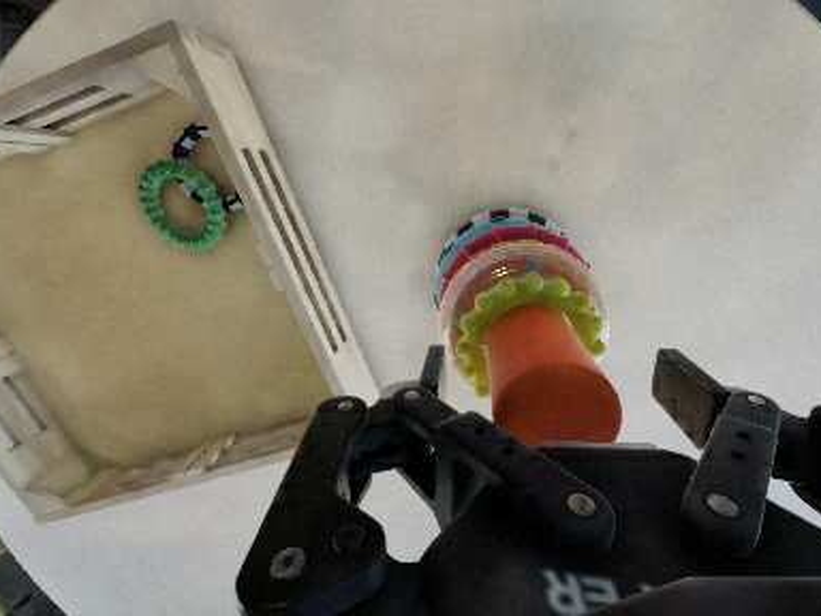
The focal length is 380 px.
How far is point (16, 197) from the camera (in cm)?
28.8
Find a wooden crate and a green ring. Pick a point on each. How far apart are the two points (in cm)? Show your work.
Wooden crate: pixel (75, 343), depth ≈ 32.5 cm
Green ring: pixel (214, 234), depth ≈ 27.8 cm
Difference in the image plane ≈ 17.0 cm
Depth difference = 32.5 - 27.8 = 4.7 cm
Straight-line distance = √(difference in the image plane² + depth difference²) = √(17.0² + 4.7²) = 17.6 cm
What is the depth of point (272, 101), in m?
0.27
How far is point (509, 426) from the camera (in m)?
0.12
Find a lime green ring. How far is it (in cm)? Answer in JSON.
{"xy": [477, 319], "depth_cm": 16.8}
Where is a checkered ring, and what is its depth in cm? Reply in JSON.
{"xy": [180, 152], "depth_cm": 26.7}
